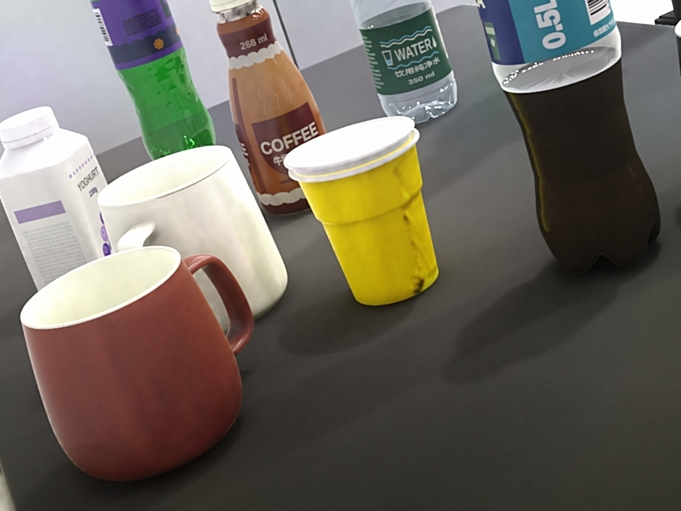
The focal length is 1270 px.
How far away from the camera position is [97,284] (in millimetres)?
637

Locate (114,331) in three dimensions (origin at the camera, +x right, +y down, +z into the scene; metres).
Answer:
(-0.100, 0.034, 0.562)

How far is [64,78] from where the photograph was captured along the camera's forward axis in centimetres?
122.8

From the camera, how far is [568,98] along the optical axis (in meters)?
0.61

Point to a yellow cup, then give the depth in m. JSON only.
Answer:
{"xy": [388, 236], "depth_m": 0.677}

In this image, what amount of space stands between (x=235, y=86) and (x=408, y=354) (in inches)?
11.82

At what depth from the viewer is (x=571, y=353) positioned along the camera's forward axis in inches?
22.86

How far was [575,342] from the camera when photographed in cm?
58.9

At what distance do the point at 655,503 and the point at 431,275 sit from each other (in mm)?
260

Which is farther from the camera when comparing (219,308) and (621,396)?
(219,308)

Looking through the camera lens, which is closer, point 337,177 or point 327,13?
point 337,177

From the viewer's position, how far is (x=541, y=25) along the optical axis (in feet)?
1.94

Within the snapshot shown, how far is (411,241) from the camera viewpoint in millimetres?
684

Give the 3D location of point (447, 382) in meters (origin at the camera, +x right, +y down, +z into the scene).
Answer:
(0.050, 0.059, 0.593)

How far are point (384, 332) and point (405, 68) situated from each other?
36.0cm

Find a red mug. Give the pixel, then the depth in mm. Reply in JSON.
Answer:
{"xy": [134, 381], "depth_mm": 567}

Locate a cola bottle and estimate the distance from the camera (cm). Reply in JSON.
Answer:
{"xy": [560, 110], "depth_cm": 60.9}

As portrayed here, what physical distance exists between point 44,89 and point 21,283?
0.34 meters

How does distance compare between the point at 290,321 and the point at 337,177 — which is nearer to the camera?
the point at 337,177

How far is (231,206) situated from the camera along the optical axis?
0.72 metres
